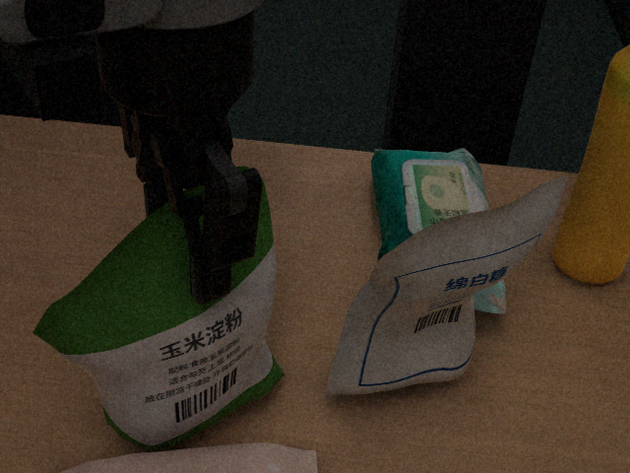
Estimate how far from the lens the spot at pixel <255, 303> is. Give it in centimeters. Answer in a sentence. Answer: The z-distance from the camera to the spot at pixel <255, 303> is 51.3 cm.
Compute the norm of the vector from the spot at pixel <223, 470> to the spot at pixel <108, 444>. Give it in centimeters. Answer in a sentence. Answer: The Euclidean distance from the spot at pixel <223, 470> to the spot at pixel <108, 444> measures 9.9 cm.
How far back from the lens is the spot at pixel <552, 137>? Give it in centimeters. Answer in a sentence. Answer: Along the camera's viewing axis, the spot at pixel <552, 137> is 221.2 cm out.
depth of the spot at pixel <523, 250>
Give it in centimeters. Answer in a sentence. Answer: The spot at pixel <523, 250> sits 52.5 cm from the camera.
How much is the distance from the spot at pixel <255, 303> to the spot at pixel <523, 250>? Give it in centimeters. Answer in a sentence. Answer: The spot at pixel <255, 303> and the spot at pixel <523, 250> sit about 17.2 cm from each other.
Which one is closer to the lens, the spot at pixel <279, 129> or the spot at pixel <108, 444>, in this image? Answer in a sentence. Answer: In this photo, of the spot at pixel <279, 129> and the spot at pixel <108, 444>, the one closer to the camera is the spot at pixel <108, 444>.
Which would the camera see as farther away: the spot at pixel <223, 470> or the spot at pixel <608, 351>? Answer in a sentence. Answer: For the spot at pixel <223, 470> versus the spot at pixel <608, 351>, the deeper object is the spot at pixel <608, 351>.
